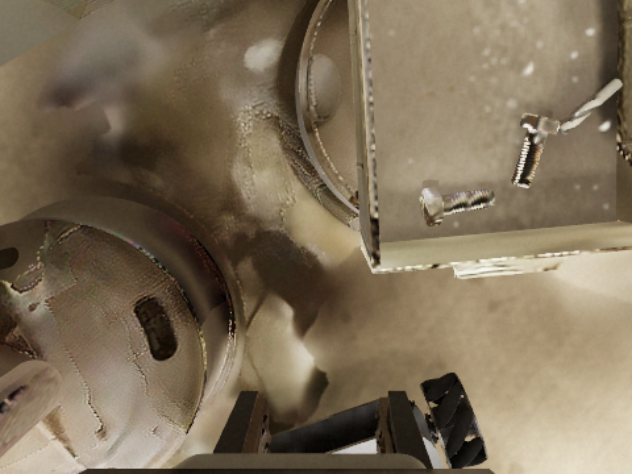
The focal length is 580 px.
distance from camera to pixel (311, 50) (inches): 38.5
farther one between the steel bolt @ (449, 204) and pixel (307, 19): pixel (307, 19)
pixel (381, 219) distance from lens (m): 0.286
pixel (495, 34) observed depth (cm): 27.4
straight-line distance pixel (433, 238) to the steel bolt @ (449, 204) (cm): 2.0
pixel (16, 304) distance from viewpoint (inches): 37.3
